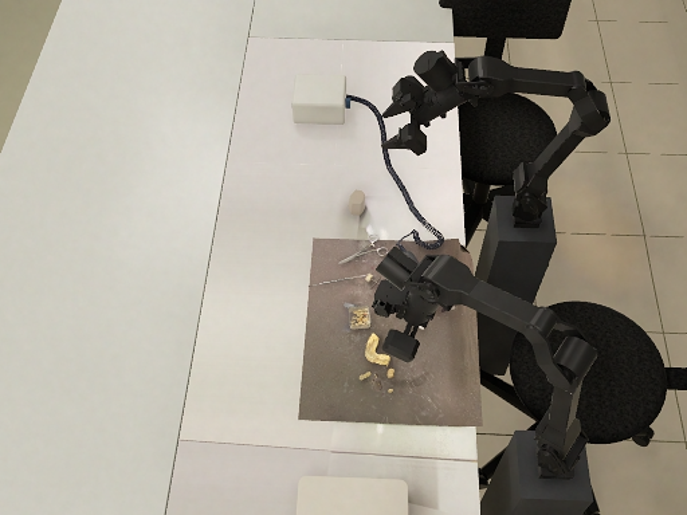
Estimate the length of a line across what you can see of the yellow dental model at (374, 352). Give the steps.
Physical size ≈ 5.9 cm
Edges: (368, 340), (381, 364)
Size in pixels = √((381 - 368)² + (364 - 340)²) = 27 px
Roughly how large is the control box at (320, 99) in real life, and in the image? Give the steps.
Physical size ≈ 15.4 cm
Edges: (292, 99), (350, 99)
Size in pixels = 350 - 292 = 58 px
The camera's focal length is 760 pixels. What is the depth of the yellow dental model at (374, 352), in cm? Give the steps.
Depth = focal length × physical size / size in pixels = 760 × 5.9 / 27 = 166.1 cm
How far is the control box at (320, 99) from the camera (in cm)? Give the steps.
Depth = focal length × physical size / size in pixels = 760 × 15.4 / 58 = 201.8 cm
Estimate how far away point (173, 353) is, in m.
1.666
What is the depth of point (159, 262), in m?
1.802
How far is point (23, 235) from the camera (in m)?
1.848
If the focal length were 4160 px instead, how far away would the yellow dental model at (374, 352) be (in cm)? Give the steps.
Depth = focal length × physical size / size in pixels = 4160 × 5.9 / 27 = 909.0 cm
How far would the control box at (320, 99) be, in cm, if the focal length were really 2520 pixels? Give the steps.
Depth = focal length × physical size / size in pixels = 2520 × 15.4 / 58 = 669.1 cm
